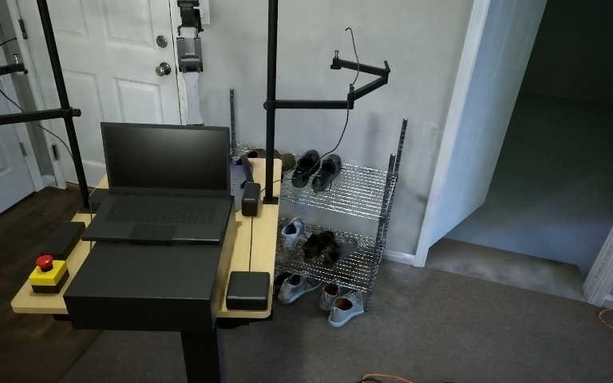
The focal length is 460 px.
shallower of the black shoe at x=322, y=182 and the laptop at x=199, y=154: laptop
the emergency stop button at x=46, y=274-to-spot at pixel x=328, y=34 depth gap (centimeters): 90
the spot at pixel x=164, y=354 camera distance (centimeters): 200
